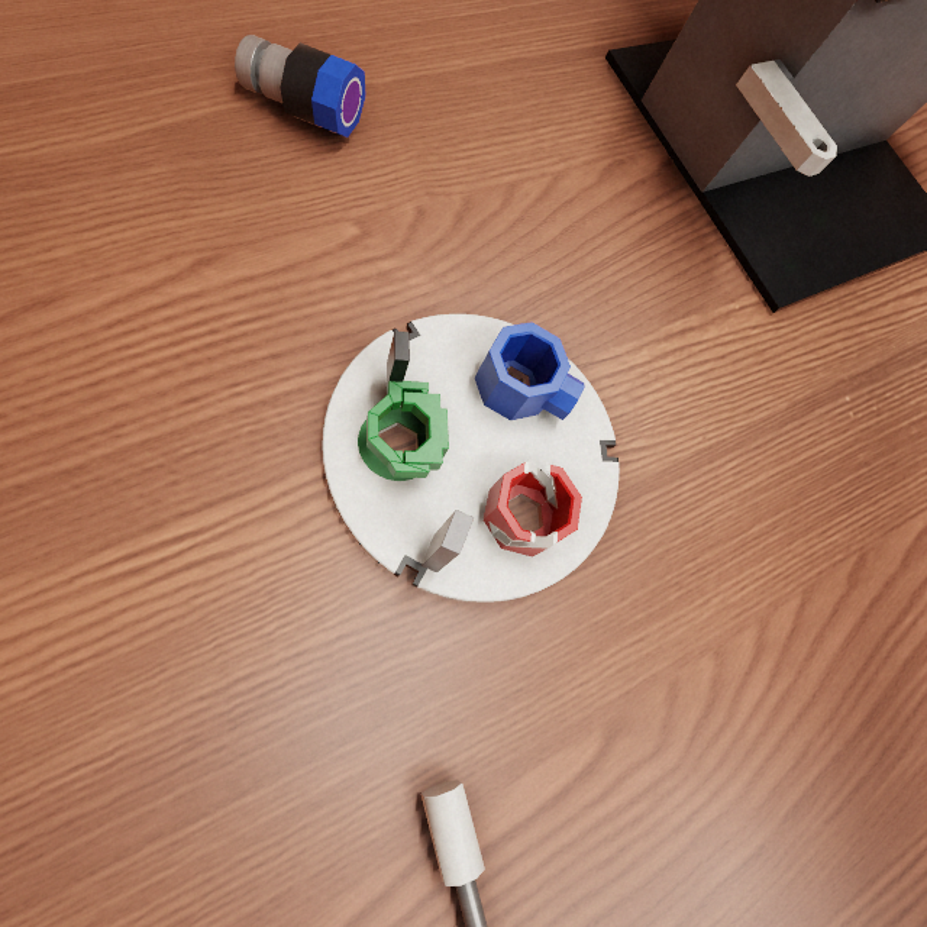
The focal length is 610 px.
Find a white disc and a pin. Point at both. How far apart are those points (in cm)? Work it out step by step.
White disc: at (438, 500), depth ≈ 28.5 cm
Pin: at (464, 859), depth ≈ 22.9 cm
Difference across the image ≈ 13.2 cm
Depth difference = 28.5 − 22.9 = 5.6 cm
Straight-line distance = √(difference across the image² + depth difference²) = √(13.2² + 5.6²) = 14.3 cm
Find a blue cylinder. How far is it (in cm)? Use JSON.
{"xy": [335, 89], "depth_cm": 31.4}
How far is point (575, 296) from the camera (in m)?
0.350
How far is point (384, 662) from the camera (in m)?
0.261
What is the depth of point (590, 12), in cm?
43.8
